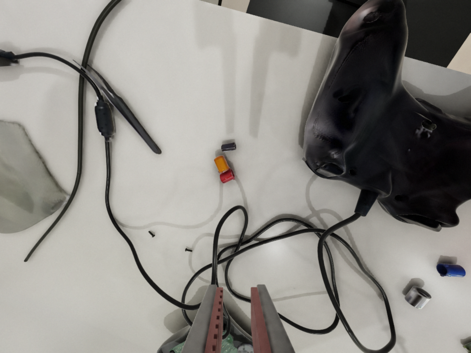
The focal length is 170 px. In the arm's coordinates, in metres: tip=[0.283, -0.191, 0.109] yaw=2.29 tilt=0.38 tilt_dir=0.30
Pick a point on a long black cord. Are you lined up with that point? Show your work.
Long black cord: pixel (81, 116)
Going straight down, the gripper lands at: (252, 208)
Offset right in the picture ~ -0.179 m
Offset up in the picture ~ 0.093 m
Picture right, in the arm's axes = (cos(yaw), sin(yaw)) = (cos(2.29), sin(2.29)) = (-0.659, 0.752)
Picture up, in the arm's axes = (-sin(yaw), cos(yaw)) = (-0.752, -0.659)
Move = offset right * picture right + offset up * picture up = -0.179 * (-0.659, 0.752) + 0.093 * (-0.752, -0.659) = (0.048, -0.196) m
Goal = tip + move = (0.283, -0.191) + (0.048, -0.196) = (0.331, -0.387) m
Length of the move = sqrt(0.048**2 + (-0.196)**2) = 0.202 m
Lined up (within 0.02 m)? 0.202 >= 0.02, so no
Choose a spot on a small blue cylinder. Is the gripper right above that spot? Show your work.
Small blue cylinder: pixel (454, 271)
Going straight down, the gripper lands at: (252, 208)
Offset right in the picture ~ 0.183 m
Offset up in the picture ~ -0.043 m
Picture right, in the arm's axes = (cos(yaw), sin(yaw)) = (cos(2.29), sin(2.29)) = (-0.659, 0.752)
Picture up, in the arm's axes = (-sin(yaw), cos(yaw)) = (-0.752, -0.659)
Move = offset right * picture right + offset up * picture up = 0.183 * (-0.659, 0.752) + (-0.043) * (-0.752, -0.659) = (-0.088, 0.166) m
Goal = tip + move = (0.283, -0.191) + (-0.088, 0.166) = (0.195, -0.025) m
Length of the move = sqrt((-0.088)**2 + 0.166**2) = 0.188 m
Lined up (within 0.02 m)? 0.188 >= 0.02, so no
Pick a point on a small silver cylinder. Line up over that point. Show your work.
Small silver cylinder: pixel (421, 297)
Going straight down, the gripper lands at: (252, 208)
Offset right in the picture ~ 0.164 m
Offset up in the picture ~ -0.075 m
Picture right, in the arm's axes = (cos(yaw), sin(yaw)) = (cos(2.29), sin(2.29)) = (-0.659, 0.752)
Picture up, in the arm's axes = (-sin(yaw), cos(yaw)) = (-0.752, -0.659)
Move = offset right * picture right + offset up * picture up = 0.164 * (-0.659, 0.752) + (-0.075) * (-0.752, -0.659) = (-0.052, 0.173) m
Goal = tip + move = (0.283, -0.191) + (-0.052, 0.173) = (0.231, -0.018) m
Length of the move = sqrt((-0.052)**2 + 0.173**2) = 0.181 m
Lined up before moving (within 0.02 m)? 0.181 >= 0.02, so no
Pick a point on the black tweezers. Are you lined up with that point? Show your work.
Black tweezers: pixel (115, 101)
Going straight down, the gripper lands at: (252, 208)
Offset right in the picture ~ -0.132 m
Offset up in the picture ~ 0.105 m
Picture right, in the arm's axes = (cos(yaw), sin(yaw)) = (cos(2.29), sin(2.29)) = (-0.659, 0.752)
Picture up, in the arm's axes = (-sin(yaw), cos(yaw)) = (-0.752, -0.659)
Move = offset right * picture right + offset up * picture up = -0.132 * (-0.659, 0.752) + 0.105 * (-0.752, -0.659) = (0.008, -0.168) m
Goal = tip + move = (0.283, -0.191) + (0.008, -0.168) = (0.291, -0.359) m
Length of the move = sqrt(0.008**2 + (-0.168)**2) = 0.168 m
Lined up (within 0.02 m)? 0.168 >= 0.02, so no
